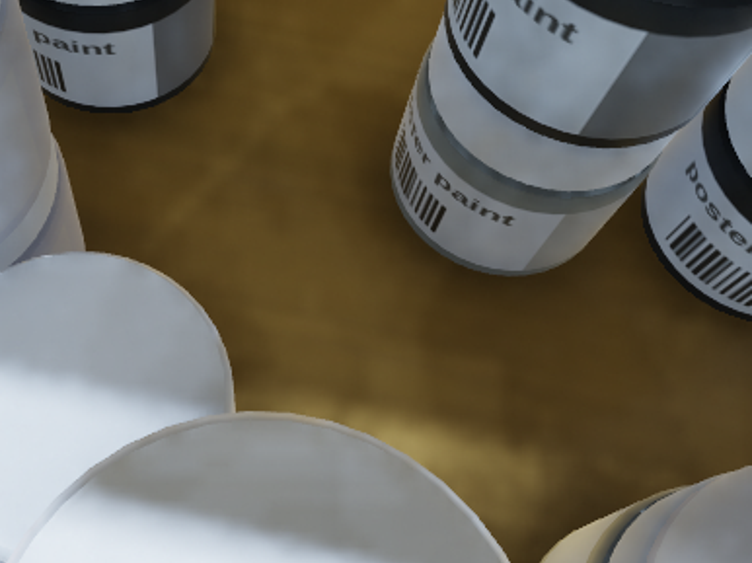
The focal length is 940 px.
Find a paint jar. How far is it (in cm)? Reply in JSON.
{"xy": [499, 211], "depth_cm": 17.6}
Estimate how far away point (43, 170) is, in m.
0.14
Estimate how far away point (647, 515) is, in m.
0.14
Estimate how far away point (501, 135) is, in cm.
16.0
